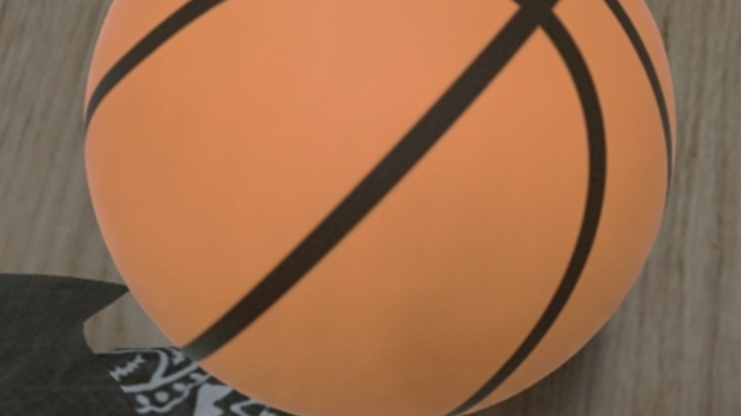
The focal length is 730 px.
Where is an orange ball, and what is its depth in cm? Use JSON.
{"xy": [450, 227], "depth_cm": 9.9}
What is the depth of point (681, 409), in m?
0.203
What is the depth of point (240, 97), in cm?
10.0
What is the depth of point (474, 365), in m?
0.113
